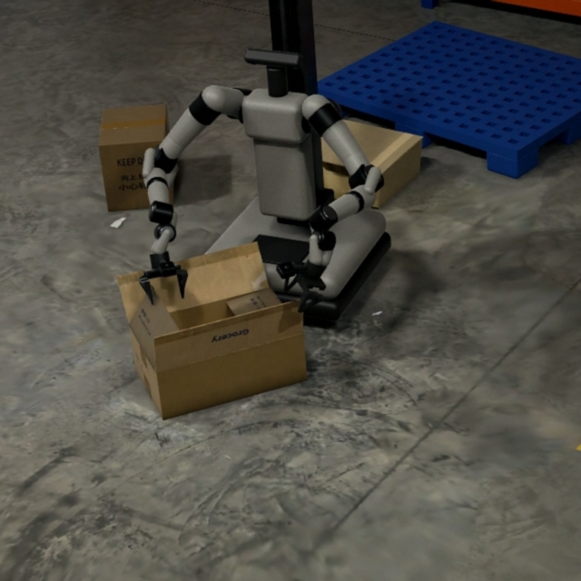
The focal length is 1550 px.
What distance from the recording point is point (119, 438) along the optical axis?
4.421 m

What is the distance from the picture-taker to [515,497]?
407.5 cm

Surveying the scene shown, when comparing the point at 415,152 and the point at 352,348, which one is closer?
the point at 352,348

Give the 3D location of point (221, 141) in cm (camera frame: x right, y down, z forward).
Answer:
(-27.0, -58.1, 601.5)

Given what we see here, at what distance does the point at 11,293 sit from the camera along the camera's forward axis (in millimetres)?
5145

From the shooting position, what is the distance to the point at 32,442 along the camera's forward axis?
443.1cm

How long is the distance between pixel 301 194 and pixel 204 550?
1272 millimetres

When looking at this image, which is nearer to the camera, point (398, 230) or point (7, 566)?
point (7, 566)

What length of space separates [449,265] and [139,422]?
123.9 centimetres

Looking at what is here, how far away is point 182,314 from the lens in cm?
467.0

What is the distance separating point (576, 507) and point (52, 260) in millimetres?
2131

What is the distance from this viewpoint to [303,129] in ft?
15.187

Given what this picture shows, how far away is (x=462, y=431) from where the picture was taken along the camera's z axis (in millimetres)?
4334

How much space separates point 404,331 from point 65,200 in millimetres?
1553

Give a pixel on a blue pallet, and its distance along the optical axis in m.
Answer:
(478, 107), 5.832 m

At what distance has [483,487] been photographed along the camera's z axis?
411.9 cm

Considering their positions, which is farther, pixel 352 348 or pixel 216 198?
pixel 216 198

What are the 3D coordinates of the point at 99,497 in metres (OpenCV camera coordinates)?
(-0.518, 0.563, 4.196)
